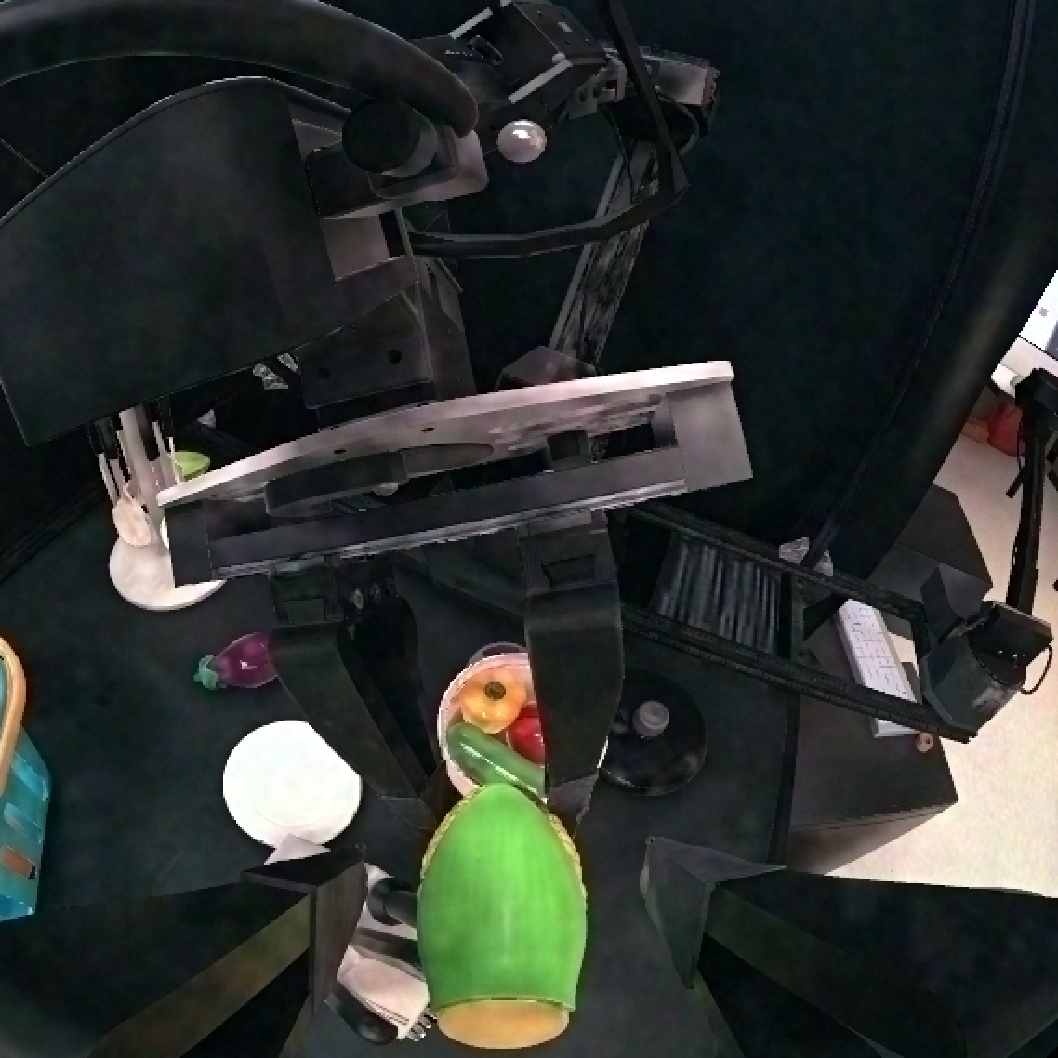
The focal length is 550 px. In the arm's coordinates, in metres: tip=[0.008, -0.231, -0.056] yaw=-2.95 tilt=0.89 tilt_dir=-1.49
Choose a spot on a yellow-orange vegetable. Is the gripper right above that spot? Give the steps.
Yellow-orange vegetable: pixel (489, 711)
Going straight down, the gripper lands at: (500, 870)
Error right in the image ≈ 0.025 m
Error up in the image ≈ 0.156 m
Image right, in the arm's axes = (cos(yaw), sin(yaw)) = (cos(-2.95), sin(-2.95)) = (-0.982, -0.190)
Image up, in the arm's axes = (-sin(yaw), cos(yaw)) = (0.190, -0.982)
Move = error right × image right + error up × image up = 0.025 × (-0.982, -0.190) + 0.156 × (0.190, -0.982) = (0.005, -0.158) m
New position = tip + move = (0.008, -0.231) + (0.005, -0.158) = (0.013, -0.389) m
Distance to move = √(0.005² + (-0.158)²) = 0.158 m
Lined up (within 0.02 m)? 0.158 ≥ 0.02, so no
